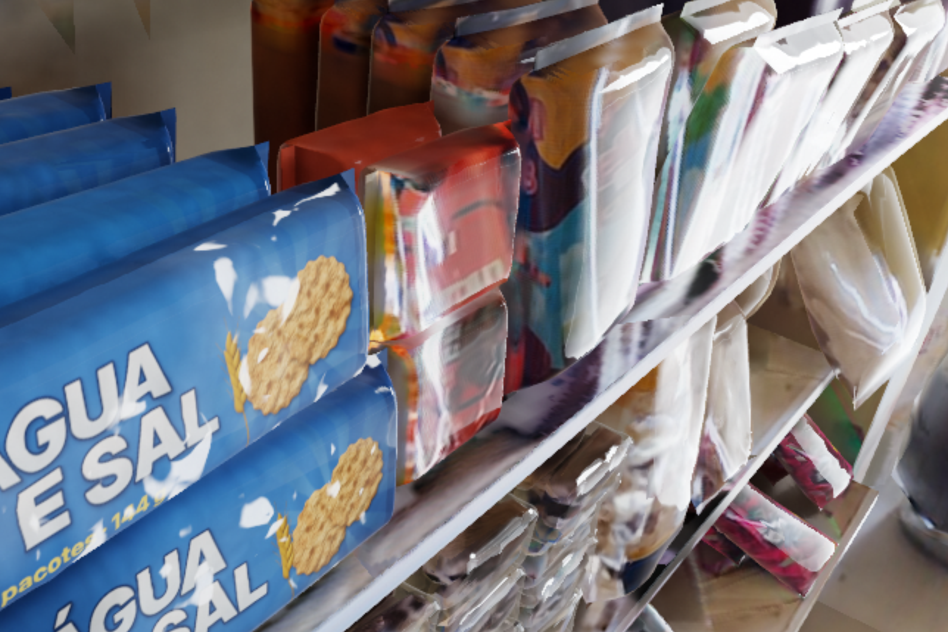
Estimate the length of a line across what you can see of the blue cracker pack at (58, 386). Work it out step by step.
Physical span ≈ 8.4 cm
Opposite edges: (23, 297), (117, 533)
Span in the image = √((117 - 23)² + (533 - 297)²) = 254 px
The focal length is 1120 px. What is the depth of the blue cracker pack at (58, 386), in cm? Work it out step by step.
Depth = focal length × physical span / span in the image = 1120 × 8.4 / 254 = 37.0 cm
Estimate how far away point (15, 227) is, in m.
0.39
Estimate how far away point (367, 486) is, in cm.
49.9
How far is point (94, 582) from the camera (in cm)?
37.7
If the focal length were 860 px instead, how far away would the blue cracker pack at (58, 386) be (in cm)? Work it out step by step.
Depth = focal length × physical span / span in the image = 860 × 8.4 / 254 = 28.4 cm
